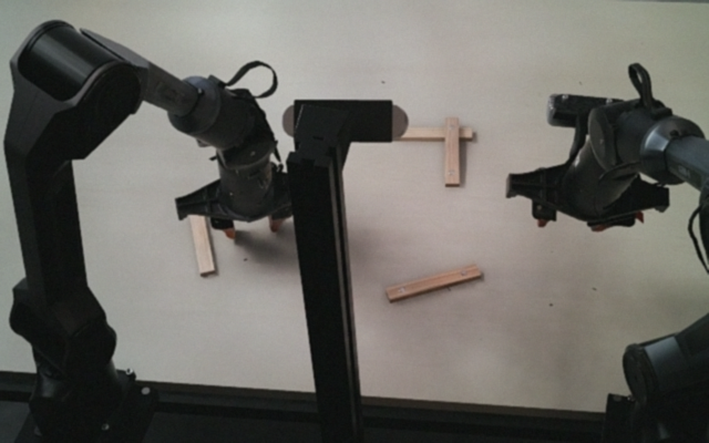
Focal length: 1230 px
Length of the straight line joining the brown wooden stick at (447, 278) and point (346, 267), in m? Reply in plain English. The estimated distance from point (346, 267) to the brown wooden stick at (447, 278) is 0.49 m.
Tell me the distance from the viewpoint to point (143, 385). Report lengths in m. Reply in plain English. Point (143, 385) appears at a camera distance of 1.35 m.
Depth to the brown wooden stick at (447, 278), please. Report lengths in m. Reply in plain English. Looking through the camera, the brown wooden stick at (447, 278) is about 1.40 m away.
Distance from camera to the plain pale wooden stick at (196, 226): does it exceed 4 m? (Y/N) N.
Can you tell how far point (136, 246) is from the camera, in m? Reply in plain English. The estimated depth of point (136, 246) from the camera is 1.47 m.
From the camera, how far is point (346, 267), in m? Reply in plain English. The depth of point (346, 267) is 0.92 m.
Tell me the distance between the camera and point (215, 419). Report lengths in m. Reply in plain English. The depth of point (215, 419) is 2.19 m.
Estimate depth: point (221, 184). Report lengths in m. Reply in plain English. By my estimate, point (221, 184) is 1.40 m from the camera.
